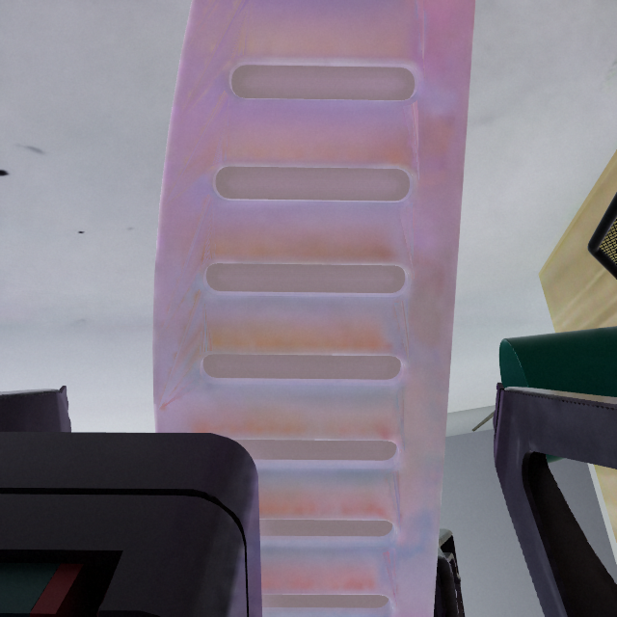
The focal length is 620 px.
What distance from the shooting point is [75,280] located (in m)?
0.521

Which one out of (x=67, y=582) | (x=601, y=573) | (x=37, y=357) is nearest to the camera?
(x=67, y=582)

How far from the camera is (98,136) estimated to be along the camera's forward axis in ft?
1.107

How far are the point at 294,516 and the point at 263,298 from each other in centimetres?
4.4

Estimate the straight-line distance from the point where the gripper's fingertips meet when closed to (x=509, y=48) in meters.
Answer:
0.268

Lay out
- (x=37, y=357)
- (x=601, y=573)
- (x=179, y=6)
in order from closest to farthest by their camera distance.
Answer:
(x=601, y=573) < (x=179, y=6) < (x=37, y=357)

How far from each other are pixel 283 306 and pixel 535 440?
4.9 centimetres

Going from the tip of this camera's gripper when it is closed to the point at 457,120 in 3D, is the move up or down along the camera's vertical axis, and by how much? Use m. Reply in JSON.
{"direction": "up", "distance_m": 0.055}

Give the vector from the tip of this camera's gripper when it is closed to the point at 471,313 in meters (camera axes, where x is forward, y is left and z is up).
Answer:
(0.701, -0.224, 0.016)

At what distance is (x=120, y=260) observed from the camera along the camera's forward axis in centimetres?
49.7

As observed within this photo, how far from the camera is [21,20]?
0.255 meters

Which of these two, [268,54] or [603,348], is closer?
[268,54]

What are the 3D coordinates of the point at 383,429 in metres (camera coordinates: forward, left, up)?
(0.119, -0.014, -0.023)

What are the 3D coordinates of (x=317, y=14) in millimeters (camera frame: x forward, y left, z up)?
(102, -2, 48)

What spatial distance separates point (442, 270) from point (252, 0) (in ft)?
0.183

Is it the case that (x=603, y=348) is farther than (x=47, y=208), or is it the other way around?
(x=47, y=208)

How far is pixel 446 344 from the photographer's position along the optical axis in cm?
11.5

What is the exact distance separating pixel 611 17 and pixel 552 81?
0.158 feet

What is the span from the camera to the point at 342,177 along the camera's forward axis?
116 millimetres

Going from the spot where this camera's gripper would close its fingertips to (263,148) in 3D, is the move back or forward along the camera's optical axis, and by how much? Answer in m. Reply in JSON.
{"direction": "back", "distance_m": 0.023}

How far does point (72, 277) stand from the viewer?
0.514m

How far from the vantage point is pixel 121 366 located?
82.0 centimetres

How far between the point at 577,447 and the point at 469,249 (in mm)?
522

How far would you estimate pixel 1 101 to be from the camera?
30.0 centimetres

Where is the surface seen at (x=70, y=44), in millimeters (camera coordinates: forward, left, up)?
(272, 104, 115)

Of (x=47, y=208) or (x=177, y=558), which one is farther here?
(x=47, y=208)

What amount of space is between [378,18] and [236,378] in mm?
69
